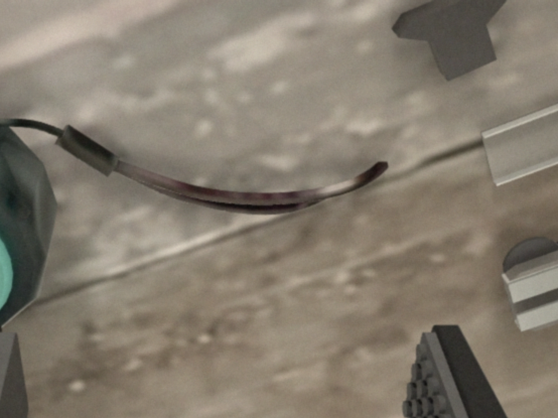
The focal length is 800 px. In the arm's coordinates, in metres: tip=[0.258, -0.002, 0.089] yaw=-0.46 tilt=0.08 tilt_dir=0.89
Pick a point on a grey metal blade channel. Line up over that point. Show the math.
Grey metal blade channel: pixel (522, 141)
Where the gripper would land: (192, 107)
Error right in the picture: about 0.107 m
Error up in the picture: about -0.012 m
Picture right, in the arm's axes = (cos(yaw), sin(yaw)) = (cos(-0.46), sin(-0.46)) = (0.896, -0.444)
Picture up, in the arm's axes = (-sin(yaw), cos(yaw)) = (0.444, 0.896)
Move = error right * picture right + error up * picture up = 0.107 * (0.896, -0.444) + (-0.012) * (0.444, 0.896) = (0.091, -0.058) m
Target = tip + move = (0.258, -0.002) + (0.091, -0.058) = (0.349, -0.060) m
Distance to move = sqrt(0.091^2 + (-0.058)^2) = 0.108 m
Already lined up (within 0.02 m)? 0.108 >= 0.02, so no
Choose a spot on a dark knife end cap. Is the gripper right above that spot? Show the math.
Dark knife end cap: pixel (460, 53)
Where the gripper would land: (192, 107)
Error right in the picture: about 0.078 m
Error up in the picture: about 0.021 m
Picture right, in the arm's axes = (cos(yaw), sin(yaw)) = (cos(-0.46), sin(-0.46)) = (0.896, -0.444)
Picture up, in the arm's axes = (-sin(yaw), cos(yaw)) = (0.444, 0.896)
Move = error right * picture right + error up * picture up = 0.078 * (0.896, -0.444) + 0.021 * (0.444, 0.896) = (0.079, -0.016) m
Target = tip + move = (0.258, -0.002) + (0.079, -0.016) = (0.337, -0.018) m
Distance to move = sqrt(0.079^2 + (-0.016)^2) = 0.081 m
Lined up (within 0.02 m)? 0.081 >= 0.02, so no
